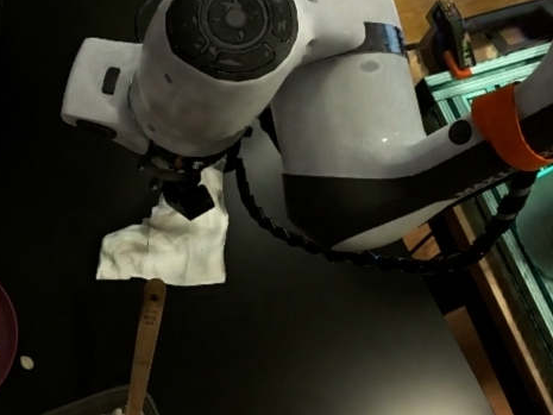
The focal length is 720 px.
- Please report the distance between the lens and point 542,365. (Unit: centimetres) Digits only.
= 88.2
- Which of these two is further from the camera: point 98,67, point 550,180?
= point 550,180
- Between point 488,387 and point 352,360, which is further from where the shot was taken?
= point 488,387
